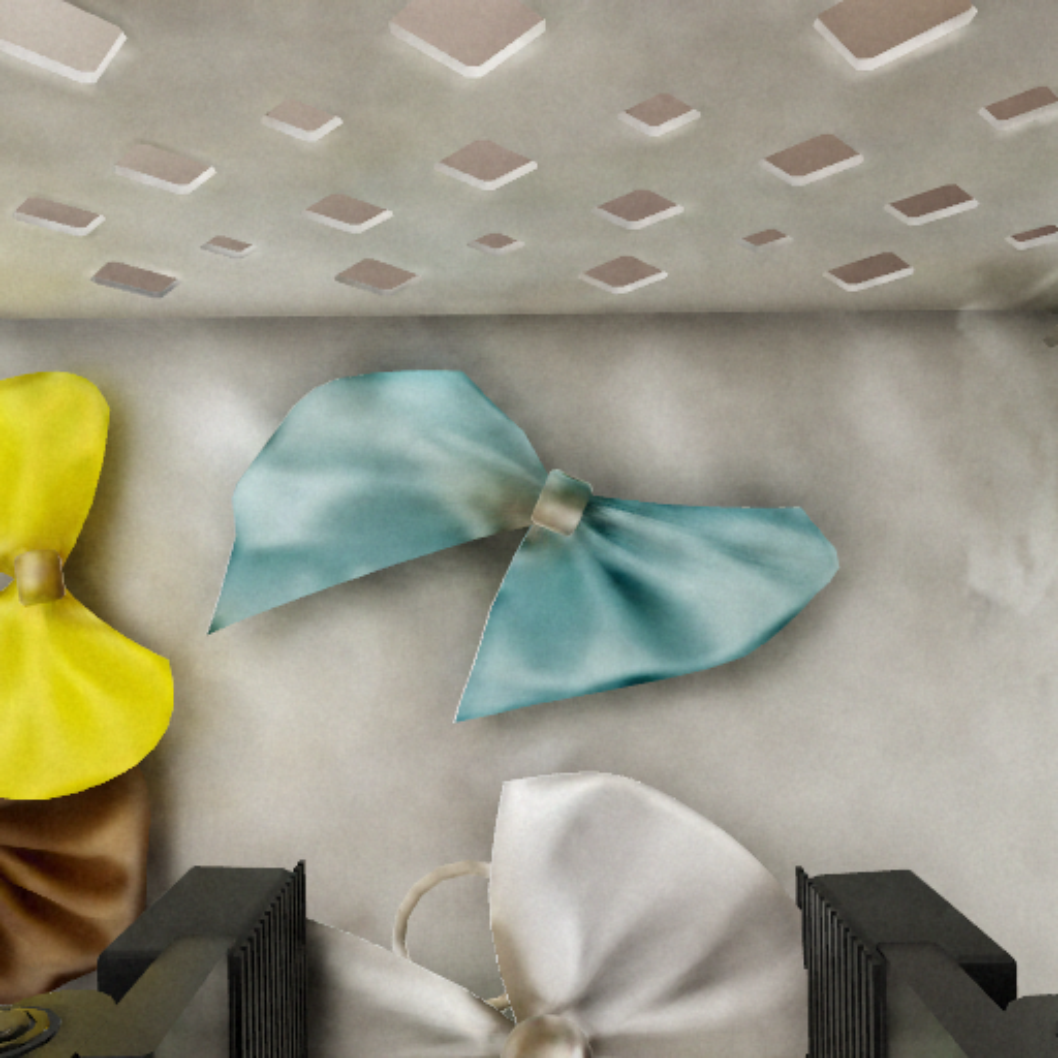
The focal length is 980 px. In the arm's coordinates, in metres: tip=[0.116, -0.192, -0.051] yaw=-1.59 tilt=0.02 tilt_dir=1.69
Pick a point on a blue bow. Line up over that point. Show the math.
Blue bow: pixel (304, 501)
Spot straight below the gripper: (550, 851)
Gap right in the picture ≈ -0.025 m
Gap up in the picture ≈ 0.038 m
Picture right, in the arm's axes = (cos(yaw), sin(yaw)) = (cos(-1.59), sin(-1.59)) = (-0.019, -1.000)
Picture up, in the arm's axes = (-sin(yaw), cos(yaw)) = (1.000, -0.019)
Move = gap right * picture right + gap up * picture up = -0.025 * (-0.019, -1.000) + 0.038 * (1.000, -0.019) = (0.038, 0.024) m
New position = tip + move = (0.116, -0.192) + (0.038, 0.024) = (0.154, -0.168) m
Distance to move = sqrt(0.038^2 + 0.024^2) = 0.045 m
Lined up before the move (within 0.02 m)? 0.045 >= 0.02, so no
